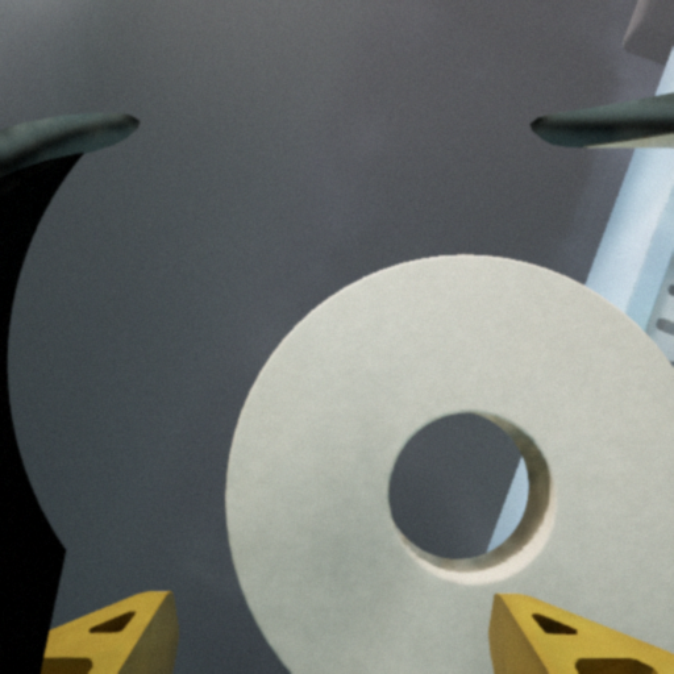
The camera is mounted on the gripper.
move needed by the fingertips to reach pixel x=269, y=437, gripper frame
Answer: 2 centimeters left, 1 centimeter up, 4 centimeters forward
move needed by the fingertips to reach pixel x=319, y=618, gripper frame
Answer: 0 centimeters left, 3 centimeters down, 2 centimeters forward
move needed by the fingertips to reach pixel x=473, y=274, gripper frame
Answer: 4 centimeters right, 5 centimeters up, 6 centimeters forward
